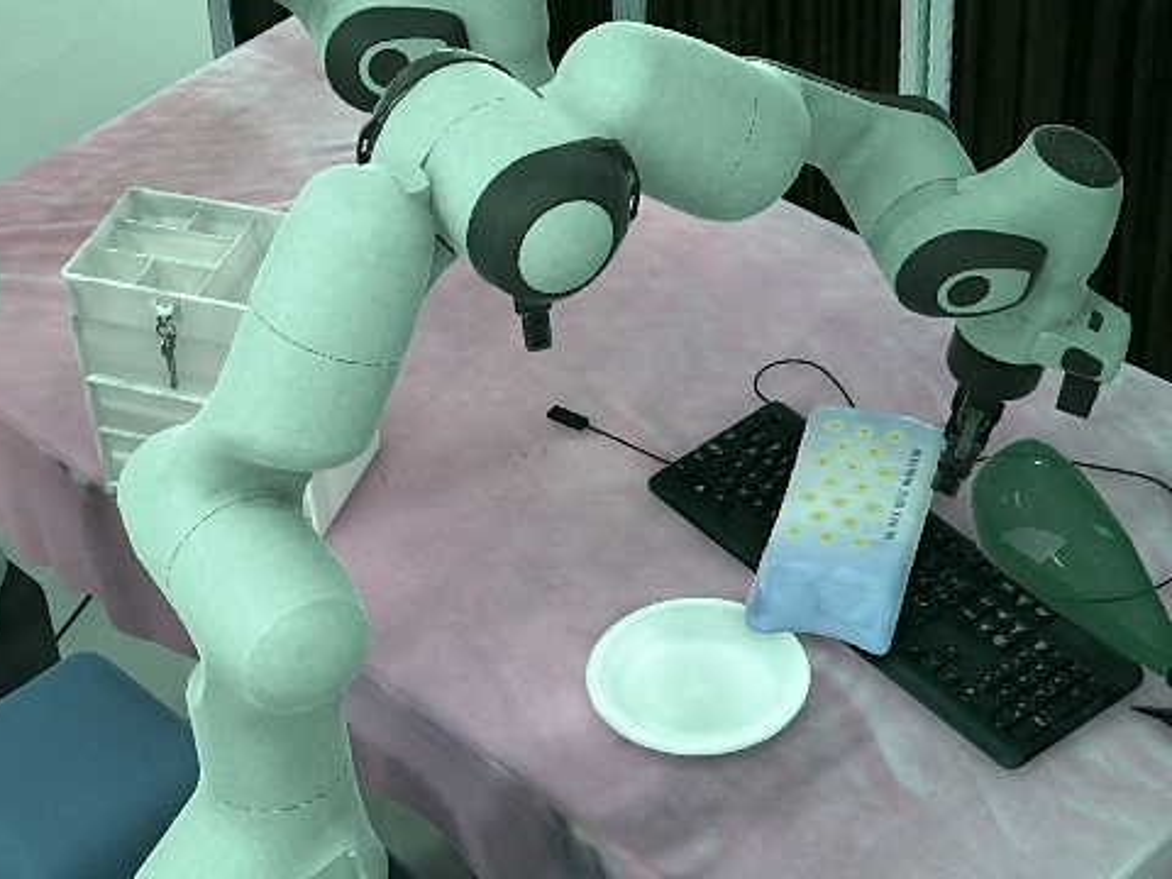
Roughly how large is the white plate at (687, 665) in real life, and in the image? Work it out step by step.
True size ≈ 17.9 cm
Opposite edges: (586, 676), (810, 676)
Size in the image = 810 - 586 = 224 px
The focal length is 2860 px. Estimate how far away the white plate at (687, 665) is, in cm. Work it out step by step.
Depth = focal length × true size / size in the image = 2860 × 17.9 / 224 = 228.5 cm
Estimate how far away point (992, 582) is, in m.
2.356
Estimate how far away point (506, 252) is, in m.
1.792
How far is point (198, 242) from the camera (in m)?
2.461
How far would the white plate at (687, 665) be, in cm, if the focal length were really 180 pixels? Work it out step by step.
Depth = focal length × true size / size in the image = 180 × 17.9 / 224 = 14.4 cm
